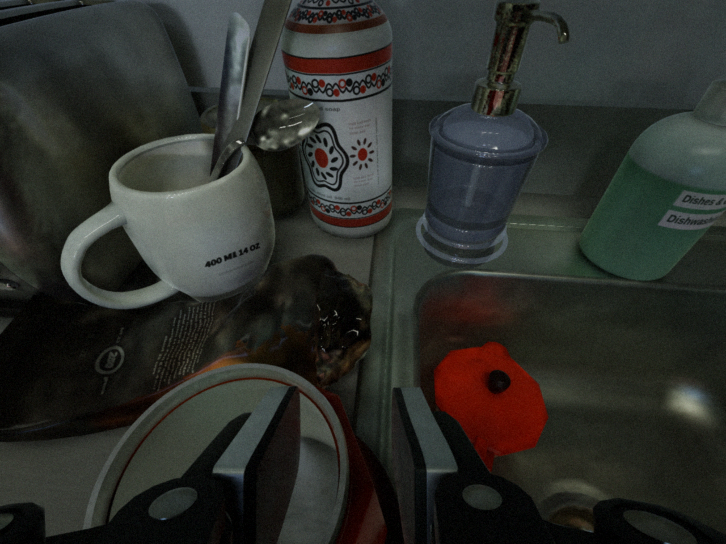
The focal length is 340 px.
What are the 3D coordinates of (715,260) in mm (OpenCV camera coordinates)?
(339, -11, 332)

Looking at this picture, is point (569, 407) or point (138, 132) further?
point (569, 407)

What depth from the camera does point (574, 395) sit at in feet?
1.352

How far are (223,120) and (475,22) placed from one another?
253 millimetres

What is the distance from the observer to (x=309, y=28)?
0.761 ft

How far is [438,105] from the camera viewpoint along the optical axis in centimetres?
35.9

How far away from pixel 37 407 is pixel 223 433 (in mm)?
219

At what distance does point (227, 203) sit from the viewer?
0.217m

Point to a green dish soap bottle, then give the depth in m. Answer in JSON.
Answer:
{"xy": [646, 203], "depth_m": 0.270}

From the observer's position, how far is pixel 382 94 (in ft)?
0.879

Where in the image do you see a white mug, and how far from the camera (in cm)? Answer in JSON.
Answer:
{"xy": [212, 224], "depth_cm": 21.6}

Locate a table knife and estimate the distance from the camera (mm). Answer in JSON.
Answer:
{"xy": [235, 78], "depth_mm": 229}

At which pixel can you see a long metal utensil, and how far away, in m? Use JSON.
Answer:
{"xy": [260, 56], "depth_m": 0.227}

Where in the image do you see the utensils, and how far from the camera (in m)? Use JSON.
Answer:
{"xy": [274, 121], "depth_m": 0.253}

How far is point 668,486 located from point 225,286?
470 mm

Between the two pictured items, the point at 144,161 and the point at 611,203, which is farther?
the point at 611,203

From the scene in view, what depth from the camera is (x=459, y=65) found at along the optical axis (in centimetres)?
34.8

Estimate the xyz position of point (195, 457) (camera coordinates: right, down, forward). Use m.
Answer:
(-0.072, 0.080, 0.148)

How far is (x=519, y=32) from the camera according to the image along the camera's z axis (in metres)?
0.212

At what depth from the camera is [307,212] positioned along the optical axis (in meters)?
0.388

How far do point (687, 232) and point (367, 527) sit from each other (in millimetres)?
319

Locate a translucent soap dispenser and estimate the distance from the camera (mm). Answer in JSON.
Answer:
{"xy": [472, 151], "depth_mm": 235}

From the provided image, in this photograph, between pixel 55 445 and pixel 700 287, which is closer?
pixel 55 445
